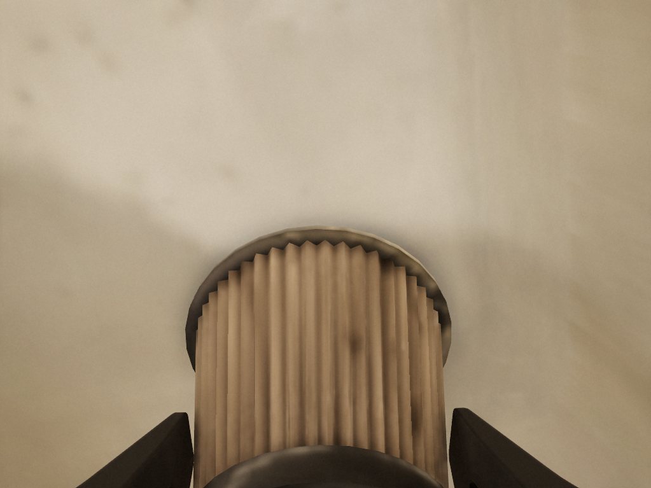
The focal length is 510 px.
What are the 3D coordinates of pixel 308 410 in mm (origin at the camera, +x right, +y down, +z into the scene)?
(-3, 28, 86)

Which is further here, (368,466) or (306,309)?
(306,309)

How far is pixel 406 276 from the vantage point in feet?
0.41

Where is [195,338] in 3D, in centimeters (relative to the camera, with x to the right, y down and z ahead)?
(-3.5, 2.5, 13.4)

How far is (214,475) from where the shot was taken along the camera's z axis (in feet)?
0.29

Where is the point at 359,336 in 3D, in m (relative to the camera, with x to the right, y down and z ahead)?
(0.007, 0.018, 0.100)

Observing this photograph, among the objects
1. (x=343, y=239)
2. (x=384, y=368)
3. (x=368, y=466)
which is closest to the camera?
(x=368, y=466)

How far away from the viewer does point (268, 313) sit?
107mm

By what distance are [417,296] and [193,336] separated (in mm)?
59

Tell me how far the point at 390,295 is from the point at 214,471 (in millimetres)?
50

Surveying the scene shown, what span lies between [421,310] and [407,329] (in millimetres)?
14

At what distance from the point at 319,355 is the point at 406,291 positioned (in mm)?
34

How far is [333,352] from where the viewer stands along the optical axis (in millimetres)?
97

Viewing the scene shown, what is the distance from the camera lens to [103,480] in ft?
0.25

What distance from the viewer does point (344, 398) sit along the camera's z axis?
0.09 meters

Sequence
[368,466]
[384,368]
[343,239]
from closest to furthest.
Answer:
[368,466] → [384,368] → [343,239]

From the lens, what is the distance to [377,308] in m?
0.11

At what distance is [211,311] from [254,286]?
0.01 metres

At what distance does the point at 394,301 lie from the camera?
113mm

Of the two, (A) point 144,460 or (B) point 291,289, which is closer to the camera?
(A) point 144,460

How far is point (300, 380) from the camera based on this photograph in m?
0.09
